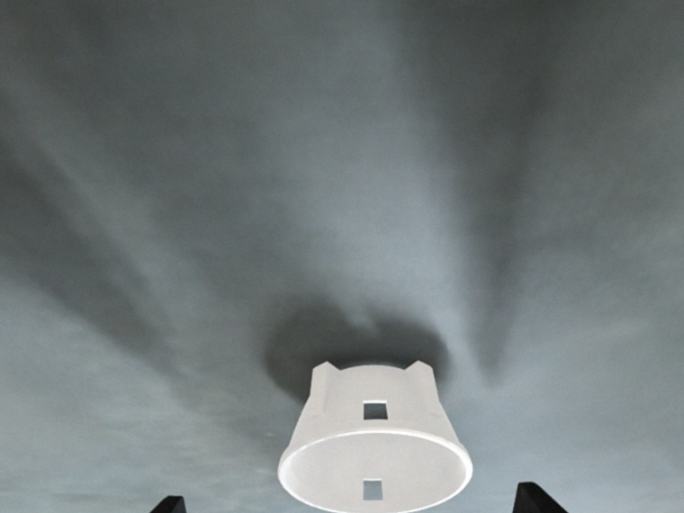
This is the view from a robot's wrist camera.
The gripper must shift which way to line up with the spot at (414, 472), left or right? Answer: Looks like right.
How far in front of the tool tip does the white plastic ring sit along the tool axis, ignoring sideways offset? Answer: 2.0 cm forward.
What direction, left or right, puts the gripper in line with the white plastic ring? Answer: For the white plastic ring, it's right.
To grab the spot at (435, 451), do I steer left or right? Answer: I'd say right.
